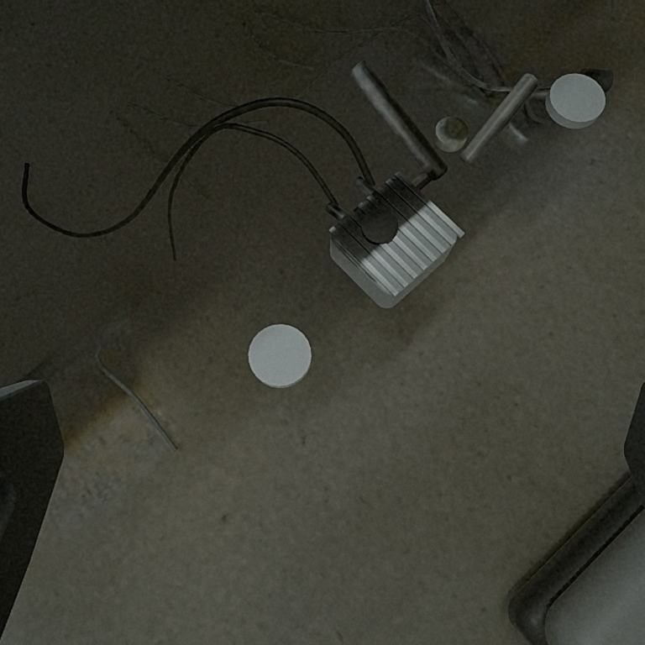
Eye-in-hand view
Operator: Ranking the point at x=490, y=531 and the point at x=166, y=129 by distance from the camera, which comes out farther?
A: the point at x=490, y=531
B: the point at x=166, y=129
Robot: B
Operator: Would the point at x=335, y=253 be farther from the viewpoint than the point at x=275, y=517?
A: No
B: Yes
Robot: A
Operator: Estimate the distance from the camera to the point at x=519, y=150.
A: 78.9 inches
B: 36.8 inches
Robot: B
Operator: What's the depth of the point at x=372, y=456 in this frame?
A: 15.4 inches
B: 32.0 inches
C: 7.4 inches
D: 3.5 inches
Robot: B
